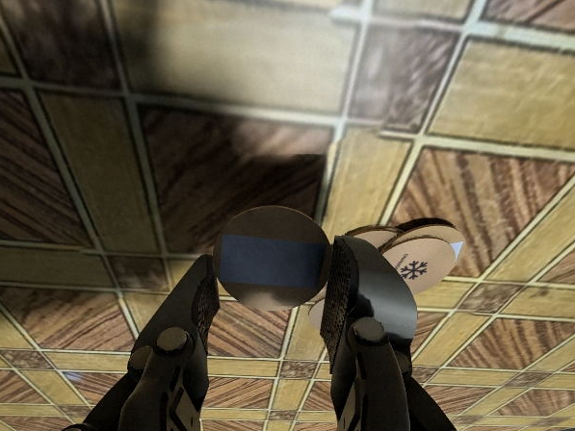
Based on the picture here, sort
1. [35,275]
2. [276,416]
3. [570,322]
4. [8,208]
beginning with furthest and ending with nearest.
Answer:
[276,416] > [570,322] > [35,275] > [8,208]

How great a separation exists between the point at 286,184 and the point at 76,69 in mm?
99

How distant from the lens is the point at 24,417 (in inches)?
12.55

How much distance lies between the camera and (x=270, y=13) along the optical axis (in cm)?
10.6

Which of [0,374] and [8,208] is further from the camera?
[0,374]

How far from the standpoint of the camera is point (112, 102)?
11.9 cm

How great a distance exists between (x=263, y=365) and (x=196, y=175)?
0.209 metres

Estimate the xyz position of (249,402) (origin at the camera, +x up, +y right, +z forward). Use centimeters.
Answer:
(-22.7, -4.6, 31.8)

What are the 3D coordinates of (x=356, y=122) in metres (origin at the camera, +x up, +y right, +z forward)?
(0.041, 0.030, 0.131)

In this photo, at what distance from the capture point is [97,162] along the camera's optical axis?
0.438 feet

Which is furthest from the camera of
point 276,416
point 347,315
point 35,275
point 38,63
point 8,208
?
point 276,416

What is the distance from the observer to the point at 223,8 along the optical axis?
104 mm

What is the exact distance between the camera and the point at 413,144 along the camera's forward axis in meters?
0.139

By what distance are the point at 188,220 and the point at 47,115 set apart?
7.6 centimetres

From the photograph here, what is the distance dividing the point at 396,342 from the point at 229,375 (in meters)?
0.246

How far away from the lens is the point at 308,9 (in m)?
0.107

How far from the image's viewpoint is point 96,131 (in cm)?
12.5

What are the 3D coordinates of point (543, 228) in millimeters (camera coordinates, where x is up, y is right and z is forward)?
(-9, 152, 176)

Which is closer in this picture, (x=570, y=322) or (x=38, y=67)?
(x=38, y=67)

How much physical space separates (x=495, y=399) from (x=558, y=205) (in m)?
0.311

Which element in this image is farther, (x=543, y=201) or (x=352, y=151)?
(x=543, y=201)

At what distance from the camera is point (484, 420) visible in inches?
15.34

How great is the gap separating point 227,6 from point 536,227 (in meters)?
0.201
